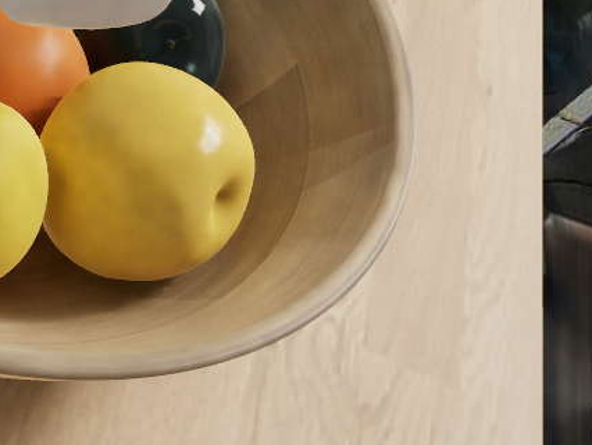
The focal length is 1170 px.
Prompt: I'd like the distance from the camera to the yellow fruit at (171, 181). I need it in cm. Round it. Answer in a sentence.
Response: Measured from the camera, the yellow fruit at (171, 181) is 38 centimetres away.

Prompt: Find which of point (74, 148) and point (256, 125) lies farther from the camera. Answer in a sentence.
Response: Comparing point (74, 148) with point (256, 125), the object at greater depth is point (256, 125).

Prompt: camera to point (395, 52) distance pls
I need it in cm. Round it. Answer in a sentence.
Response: From the viewpoint of this photo, point (395, 52) is 47 centimetres away.

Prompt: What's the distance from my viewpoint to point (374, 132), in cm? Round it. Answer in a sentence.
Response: Point (374, 132) sits 45 centimetres from the camera.

